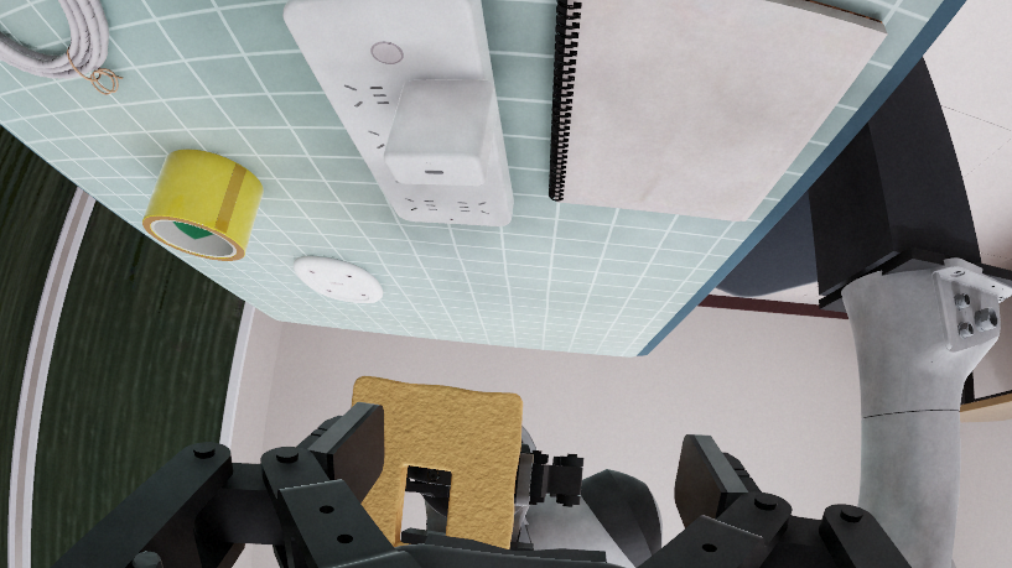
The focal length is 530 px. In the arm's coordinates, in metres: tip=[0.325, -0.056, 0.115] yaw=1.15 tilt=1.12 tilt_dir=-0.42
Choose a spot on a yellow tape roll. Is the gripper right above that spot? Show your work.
Yellow tape roll: at (222, 210)
Where the gripper would land: (574, 0)
Offset right in the image ≈ -0.264 m
Offset up in the image ≈ -0.172 m
Image right, in the arm's axes = (cos(yaw), sin(yaw)) = (cos(1.15), sin(1.15)) = (0.408, 0.913)
Image up, in the arm's axes = (-sin(yaw), cos(yaw)) = (-0.913, 0.408)
Move = offset right · image right + offset up · image up = -0.264 · (0.408, 0.913) + (-0.172) · (-0.913, 0.408) = (0.049, -0.311) m
New position = tip + move = (0.325, -0.056) + (0.049, -0.311) = (0.374, -0.367) m
Distance to move = √(0.049² + (-0.311)²) = 0.315 m
Lined up (within 0.02 m)? 0.315 ≥ 0.02, so no
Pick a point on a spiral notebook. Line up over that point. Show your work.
Spiral notebook: at (725, 81)
Where the gripper would land: (574, 0)
Offset right in the image ≈ 0.078 m
Offset up in the image ≈ -0.041 m
Image right, in the arm's axes = (cos(yaw), sin(yaw)) = (cos(1.15), sin(1.15)) = (0.408, 0.913)
Image up, in the arm's axes = (-sin(yaw), cos(yaw)) = (-0.913, 0.408)
Move = offset right · image right + offset up · image up = 0.078 · (0.408, 0.913) + (-0.041) · (-0.913, 0.408) = (0.069, 0.054) m
New position = tip + move = (0.325, -0.056) + (0.069, 0.054) = (0.394, -0.002) m
Distance to move = √(0.069² + 0.054²) = 0.088 m
Lined up to begin with (within 0.02 m)? 0.088 ≥ 0.02, so no
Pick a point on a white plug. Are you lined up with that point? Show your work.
White plug: at (456, 131)
Where the gripper would land: (574, 0)
Offset right in the image ≈ -0.048 m
Offset up in the image ≈ -0.038 m
Image right, in the arm's axes = (cos(yaw), sin(yaw)) = (cos(1.15), sin(1.15)) = (0.408, 0.913)
Image up, in the arm's axes = (-sin(yaw), cos(yaw)) = (-0.913, 0.408)
Move = offset right · image right + offset up · image up = -0.048 · (0.408, 0.913) + (-0.038) · (-0.913, 0.408) = (0.015, -0.059) m
New position = tip + move = (0.325, -0.056) + (0.015, -0.059) = (0.340, -0.115) m
Distance to move = √(0.015² + (-0.059)²) = 0.061 m
Lined up (within 0.02 m)? 0.061 ≥ 0.02, so no
